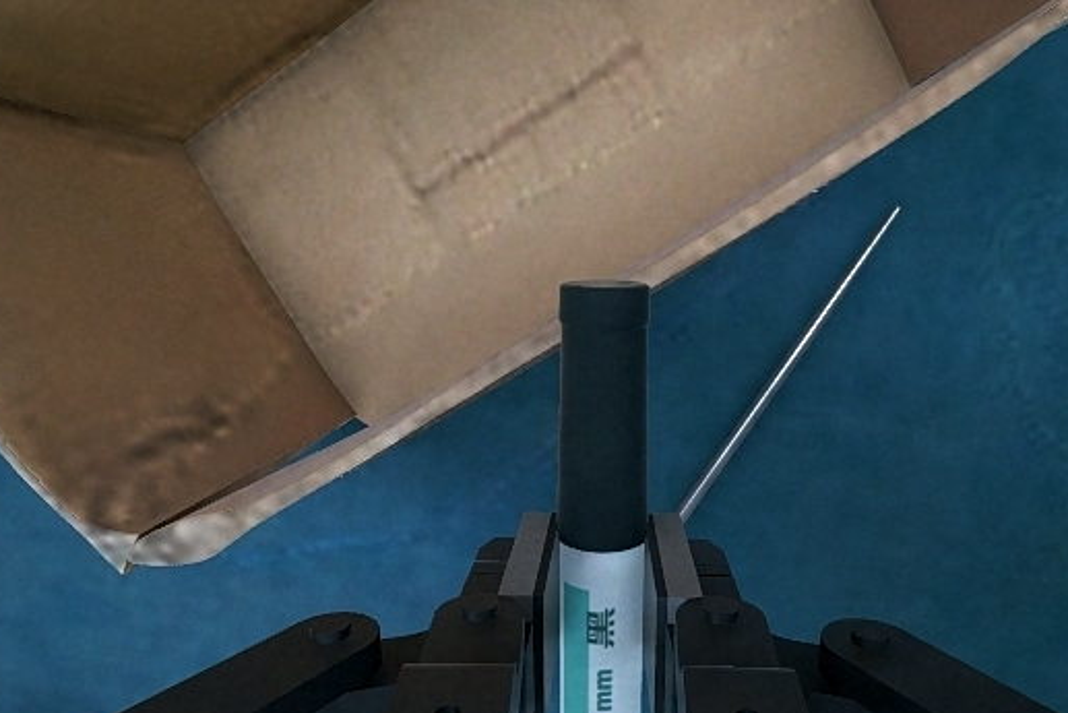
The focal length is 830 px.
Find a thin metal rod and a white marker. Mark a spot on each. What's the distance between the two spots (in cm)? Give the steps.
Thin metal rod: pixel (790, 362), depth ≈ 29.2 cm
White marker: pixel (585, 654), depth ≈ 14.6 cm
Difference in the image plane ≈ 9.3 cm
Depth difference = 29.2 − 14.6 = 14.6 cm
Total distance = √(difference in the image plane² + depth difference²) = √(9.3² + 14.6²) = 17.3 cm
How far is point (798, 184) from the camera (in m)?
0.159
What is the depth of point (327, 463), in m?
0.178
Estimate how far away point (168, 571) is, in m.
0.330
